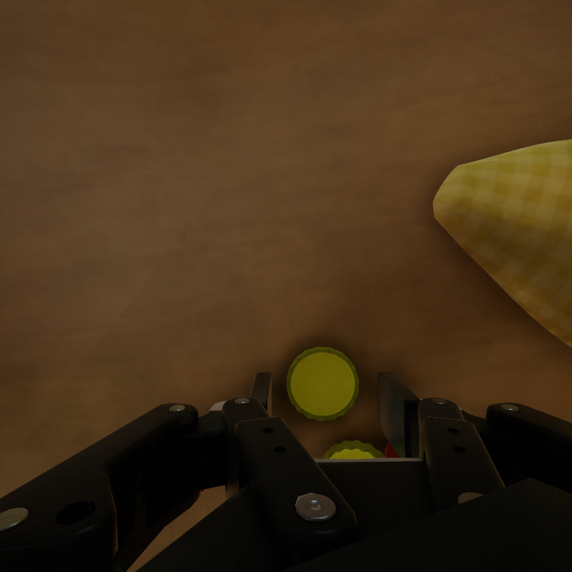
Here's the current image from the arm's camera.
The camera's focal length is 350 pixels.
Prompt: what is distance of pixel <545, 454> to the camera
(Unit: cm) Answer in JSON.
Response: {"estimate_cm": 9.6}

Prompt: What is the distance between the camera and the yellow disc at pixel <323, 379>? (Unit: cm) Answer in JSON.
Response: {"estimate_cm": 15.4}

Prompt: How far is pixel <570, 44> from where the picture was taken? (Unit: cm) Answer in JSON.
Response: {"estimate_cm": 15.1}

Prompt: How far is the yellow disc at pixel <323, 379> located from pixel <506, 333>? (Unit: cm) Answer in JSON.
Response: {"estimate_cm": 8.3}

Prompt: distance camera pixel <506, 333>
(Unit: cm) Answer in JSON.
Response: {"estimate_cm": 15.6}

